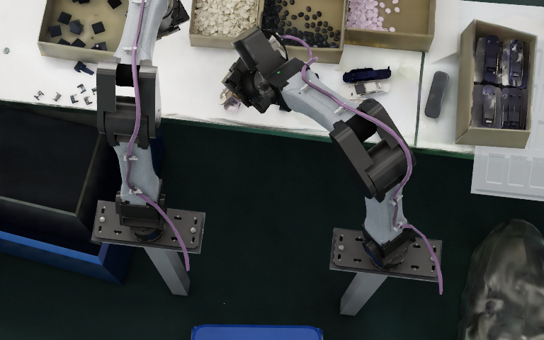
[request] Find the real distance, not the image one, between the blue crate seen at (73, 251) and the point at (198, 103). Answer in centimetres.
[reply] 55 cm
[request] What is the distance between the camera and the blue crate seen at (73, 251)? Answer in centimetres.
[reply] 218 cm
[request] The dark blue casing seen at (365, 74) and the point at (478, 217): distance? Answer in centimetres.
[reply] 91 cm
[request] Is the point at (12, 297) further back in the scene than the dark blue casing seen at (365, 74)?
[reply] yes
